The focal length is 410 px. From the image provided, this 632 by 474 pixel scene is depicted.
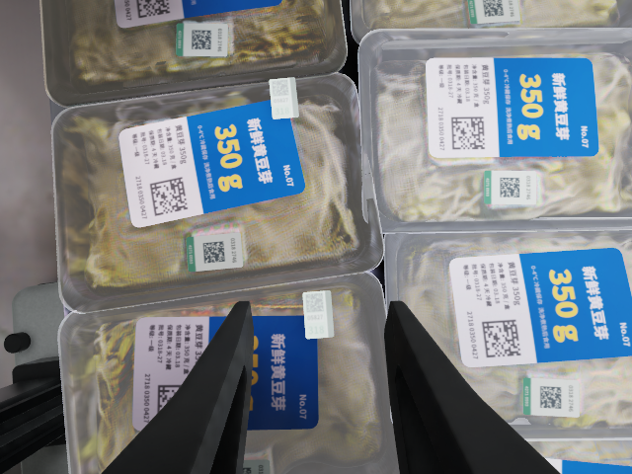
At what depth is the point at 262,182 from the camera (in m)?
0.231

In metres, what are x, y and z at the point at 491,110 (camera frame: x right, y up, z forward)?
(0.102, 0.074, 0.239)

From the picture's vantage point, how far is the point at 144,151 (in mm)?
233

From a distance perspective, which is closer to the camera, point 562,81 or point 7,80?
point 562,81

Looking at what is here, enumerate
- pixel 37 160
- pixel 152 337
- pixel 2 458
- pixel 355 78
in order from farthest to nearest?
pixel 37 160 → pixel 2 458 → pixel 355 78 → pixel 152 337

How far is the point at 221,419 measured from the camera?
2.82 inches

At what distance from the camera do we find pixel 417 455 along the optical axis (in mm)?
88

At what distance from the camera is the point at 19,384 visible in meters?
0.731

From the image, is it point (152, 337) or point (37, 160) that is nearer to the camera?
point (152, 337)

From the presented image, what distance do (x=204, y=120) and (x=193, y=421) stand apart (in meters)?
0.205

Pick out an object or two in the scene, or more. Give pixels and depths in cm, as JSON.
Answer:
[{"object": "small green label", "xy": [278, 91], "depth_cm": 24.0}]

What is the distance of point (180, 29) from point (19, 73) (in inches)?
47.22

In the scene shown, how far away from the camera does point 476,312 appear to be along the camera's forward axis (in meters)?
0.228

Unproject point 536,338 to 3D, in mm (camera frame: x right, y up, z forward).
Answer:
(121, -56, 226)

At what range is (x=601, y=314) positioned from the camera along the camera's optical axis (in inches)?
9.03

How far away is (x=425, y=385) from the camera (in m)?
0.074

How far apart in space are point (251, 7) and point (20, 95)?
119.7 cm

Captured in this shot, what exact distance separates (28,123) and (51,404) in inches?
31.24
